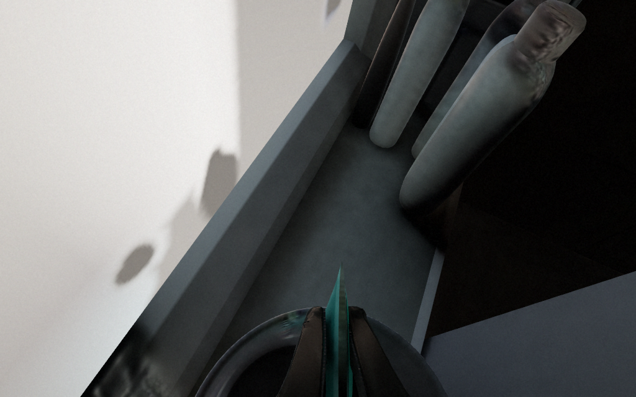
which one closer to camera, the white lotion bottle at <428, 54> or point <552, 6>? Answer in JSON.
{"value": "point <552, 6>"}
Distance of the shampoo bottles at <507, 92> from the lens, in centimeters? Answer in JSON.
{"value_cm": 21.5}
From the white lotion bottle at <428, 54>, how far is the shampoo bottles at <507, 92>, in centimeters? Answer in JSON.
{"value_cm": 9.3}
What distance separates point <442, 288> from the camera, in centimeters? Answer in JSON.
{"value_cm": 99.9}
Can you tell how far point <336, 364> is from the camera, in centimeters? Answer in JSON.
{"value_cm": 8.3}
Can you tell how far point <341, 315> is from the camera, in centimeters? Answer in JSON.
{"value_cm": 8.7}
